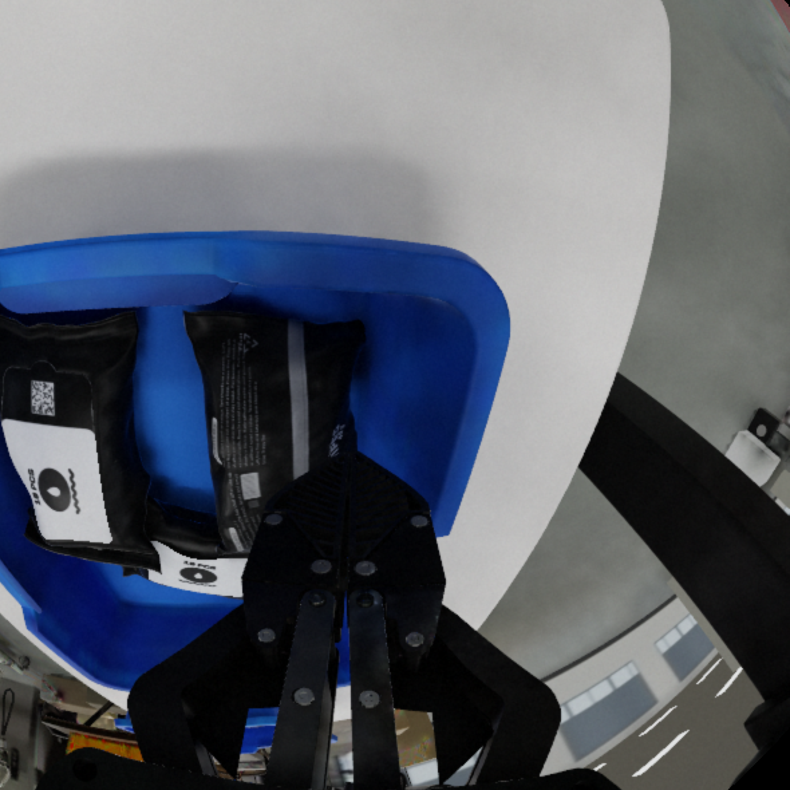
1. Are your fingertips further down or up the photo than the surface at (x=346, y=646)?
In the photo, the fingertips appear further up.
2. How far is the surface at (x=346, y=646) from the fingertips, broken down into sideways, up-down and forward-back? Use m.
It's 0.008m to the left, 0.198m down and 0.050m forward.
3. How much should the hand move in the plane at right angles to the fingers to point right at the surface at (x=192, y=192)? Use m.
Move the gripper 0.065m to the left and 0.116m up.
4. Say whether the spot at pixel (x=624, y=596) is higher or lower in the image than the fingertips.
The spot at pixel (x=624, y=596) is lower in the image.
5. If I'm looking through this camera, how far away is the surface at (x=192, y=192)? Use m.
Its depth is about 0.136m.
